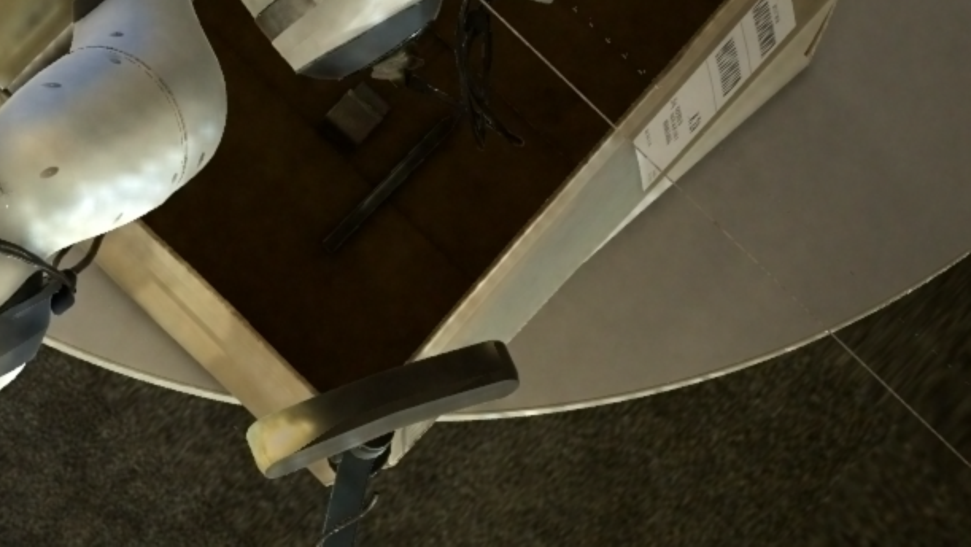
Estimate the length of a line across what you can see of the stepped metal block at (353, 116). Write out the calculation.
Actual size ≈ 4.8 cm
Edges: (333, 139), (376, 92)
Apparent size = √((376 - 333)² + (139 - 92)²) = 64 px
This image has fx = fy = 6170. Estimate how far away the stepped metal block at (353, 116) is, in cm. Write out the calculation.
Distance = focal length · actual size / apparent size = 6170 · 4.8 / 64 = 462.8 cm
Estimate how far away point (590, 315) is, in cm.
444.8
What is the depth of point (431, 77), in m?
4.467
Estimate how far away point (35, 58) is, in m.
4.203
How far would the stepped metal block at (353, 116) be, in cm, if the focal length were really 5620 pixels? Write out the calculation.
Distance = focal length · actual size / apparent size = 5620 · 4.8 / 64 = 421.5 cm
